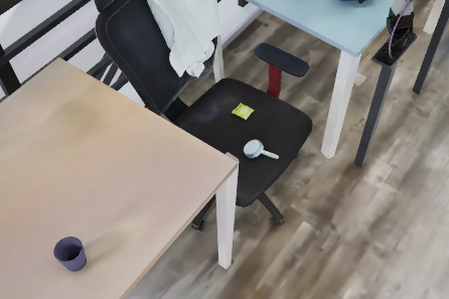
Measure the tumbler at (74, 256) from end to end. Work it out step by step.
Actual span ~ 9.9 cm
Edge pixels: (59, 241), (84, 266)
Span in pixels = sqrt((84 - 59)**2 + (266 - 241)**2) = 35 px
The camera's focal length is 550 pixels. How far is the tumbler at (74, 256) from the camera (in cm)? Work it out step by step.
Distance = focal length * actual span / span in pixels = 550 * 9.9 / 35 = 155.6 cm
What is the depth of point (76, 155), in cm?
174.7
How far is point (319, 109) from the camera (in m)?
2.865
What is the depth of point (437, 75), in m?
3.034
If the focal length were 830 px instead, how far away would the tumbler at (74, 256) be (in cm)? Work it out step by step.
Distance = focal length * actual span / span in pixels = 830 * 9.9 / 35 = 234.8 cm
